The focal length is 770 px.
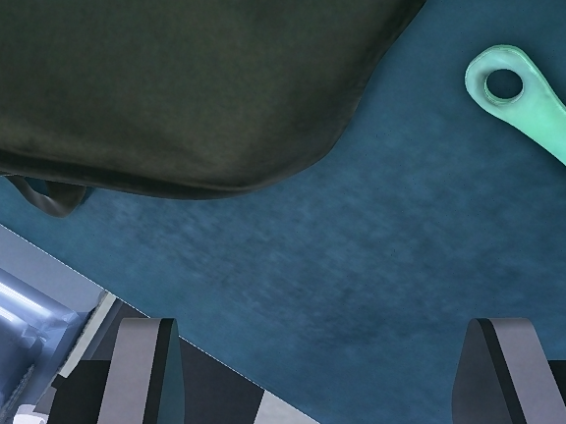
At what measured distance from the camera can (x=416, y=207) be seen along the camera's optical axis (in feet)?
1.28

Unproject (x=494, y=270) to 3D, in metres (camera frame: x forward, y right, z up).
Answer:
(0.402, 0.110, -0.030)

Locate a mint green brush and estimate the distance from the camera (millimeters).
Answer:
[564, 132], 331 millimeters

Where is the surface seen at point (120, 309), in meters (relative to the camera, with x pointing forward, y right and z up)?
(0.619, -0.132, -0.079)

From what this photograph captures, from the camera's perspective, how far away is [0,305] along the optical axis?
1.989ft

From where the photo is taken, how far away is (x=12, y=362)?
1.966ft

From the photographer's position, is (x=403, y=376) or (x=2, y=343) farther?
(x=2, y=343)

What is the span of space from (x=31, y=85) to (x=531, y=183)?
23.6 centimetres

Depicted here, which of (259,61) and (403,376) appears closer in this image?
(259,61)

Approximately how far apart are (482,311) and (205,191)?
0.547 feet

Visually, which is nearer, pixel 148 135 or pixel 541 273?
pixel 148 135

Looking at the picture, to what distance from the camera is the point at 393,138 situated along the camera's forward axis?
36.8 cm

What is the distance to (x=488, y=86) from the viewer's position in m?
0.34

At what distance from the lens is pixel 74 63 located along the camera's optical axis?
34.2 centimetres

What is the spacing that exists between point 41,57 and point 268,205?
140 millimetres

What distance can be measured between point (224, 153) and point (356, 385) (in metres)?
0.20

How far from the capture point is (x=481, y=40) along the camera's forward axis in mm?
327

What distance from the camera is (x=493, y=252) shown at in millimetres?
395
